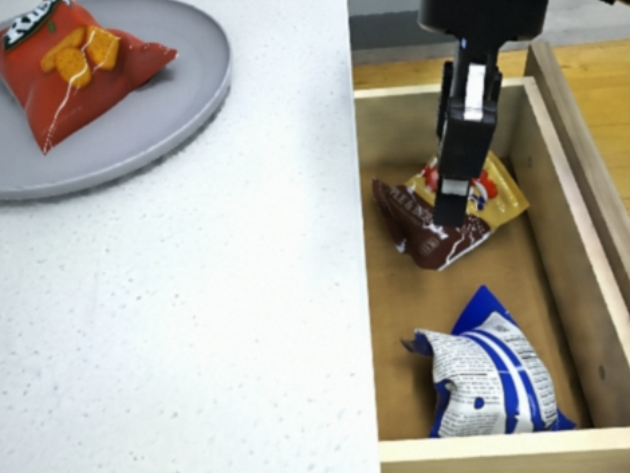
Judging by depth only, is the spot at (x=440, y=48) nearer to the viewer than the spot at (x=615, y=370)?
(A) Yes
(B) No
B
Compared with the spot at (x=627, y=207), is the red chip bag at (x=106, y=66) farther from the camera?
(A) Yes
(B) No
B
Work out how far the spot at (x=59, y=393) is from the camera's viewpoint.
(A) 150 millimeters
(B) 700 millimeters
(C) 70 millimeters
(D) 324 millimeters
D
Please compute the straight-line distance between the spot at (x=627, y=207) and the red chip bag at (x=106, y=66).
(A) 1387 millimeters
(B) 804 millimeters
A
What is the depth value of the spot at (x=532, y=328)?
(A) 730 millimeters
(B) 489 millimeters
B
